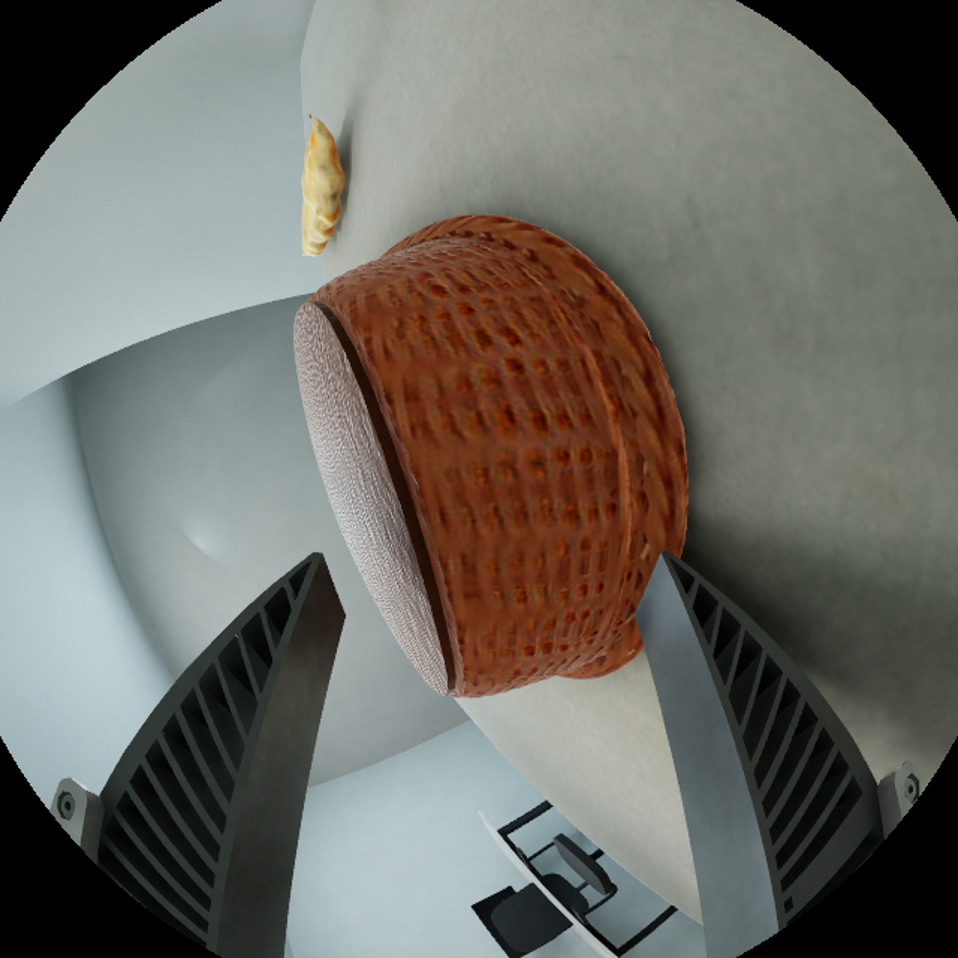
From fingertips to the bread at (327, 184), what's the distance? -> 33.6 cm
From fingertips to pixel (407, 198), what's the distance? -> 20.4 cm
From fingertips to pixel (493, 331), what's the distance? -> 6.5 cm
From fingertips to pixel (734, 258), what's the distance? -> 9.8 cm
